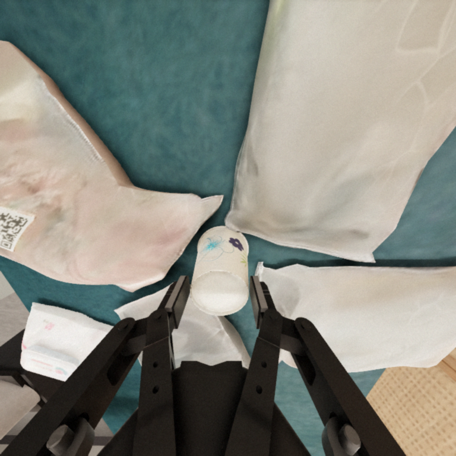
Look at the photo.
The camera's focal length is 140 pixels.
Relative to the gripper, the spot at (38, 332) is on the left.
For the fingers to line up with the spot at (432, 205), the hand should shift 10.5 in to the right.
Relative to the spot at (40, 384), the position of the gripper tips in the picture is higher.
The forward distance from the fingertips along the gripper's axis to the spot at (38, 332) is 1.4 in.
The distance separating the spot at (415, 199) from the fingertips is 10.3 in.
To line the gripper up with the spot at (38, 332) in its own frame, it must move 5.0 in down.
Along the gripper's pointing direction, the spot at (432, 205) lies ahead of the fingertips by 2.6 in.
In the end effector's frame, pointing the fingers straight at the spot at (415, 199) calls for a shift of 9.5 in to the right and 2.8 in up.
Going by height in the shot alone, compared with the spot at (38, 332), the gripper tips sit higher.
